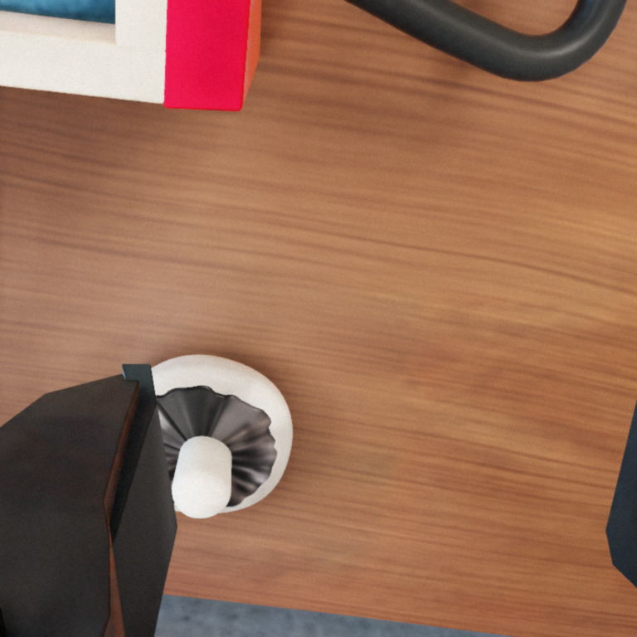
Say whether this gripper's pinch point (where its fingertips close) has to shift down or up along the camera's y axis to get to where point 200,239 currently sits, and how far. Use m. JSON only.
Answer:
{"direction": "up", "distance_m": 0.036}

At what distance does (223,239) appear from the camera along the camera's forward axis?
17.8 centimetres

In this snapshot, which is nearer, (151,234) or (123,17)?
(123,17)

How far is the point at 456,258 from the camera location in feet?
0.601

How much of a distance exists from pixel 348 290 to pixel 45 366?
0.083 m

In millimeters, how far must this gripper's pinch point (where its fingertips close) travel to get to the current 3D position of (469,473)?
136

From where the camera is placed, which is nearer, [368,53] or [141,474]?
[141,474]

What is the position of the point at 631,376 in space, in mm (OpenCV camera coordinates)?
(88, 17, 201)

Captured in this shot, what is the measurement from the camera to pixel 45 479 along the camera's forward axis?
0.059m

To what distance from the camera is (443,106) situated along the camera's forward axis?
0.167m

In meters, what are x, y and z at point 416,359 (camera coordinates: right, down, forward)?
(0.027, 0.011, 0.195)

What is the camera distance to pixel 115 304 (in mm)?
184

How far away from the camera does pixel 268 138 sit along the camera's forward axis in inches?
6.62

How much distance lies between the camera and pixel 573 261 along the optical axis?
7.30 inches

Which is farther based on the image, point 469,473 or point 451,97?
point 469,473

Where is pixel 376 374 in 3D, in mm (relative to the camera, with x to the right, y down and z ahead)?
(16, 15, 196)

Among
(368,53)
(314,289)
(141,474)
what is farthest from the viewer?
(314,289)

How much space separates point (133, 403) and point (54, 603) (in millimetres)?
25

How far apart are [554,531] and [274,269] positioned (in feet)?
0.405

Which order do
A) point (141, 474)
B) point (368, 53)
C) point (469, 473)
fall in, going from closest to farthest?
point (141, 474) → point (368, 53) → point (469, 473)

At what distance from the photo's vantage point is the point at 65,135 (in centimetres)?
16.6

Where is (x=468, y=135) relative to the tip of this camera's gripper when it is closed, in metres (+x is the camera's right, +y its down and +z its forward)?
(0.027, -0.060, 0.086)

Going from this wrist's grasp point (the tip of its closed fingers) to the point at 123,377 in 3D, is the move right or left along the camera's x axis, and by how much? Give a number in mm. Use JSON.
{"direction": "left", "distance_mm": 30}

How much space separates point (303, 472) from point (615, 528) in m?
0.133

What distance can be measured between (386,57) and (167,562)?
0.125 metres

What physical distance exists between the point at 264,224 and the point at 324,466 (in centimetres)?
7.5

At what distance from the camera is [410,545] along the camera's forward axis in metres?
0.222
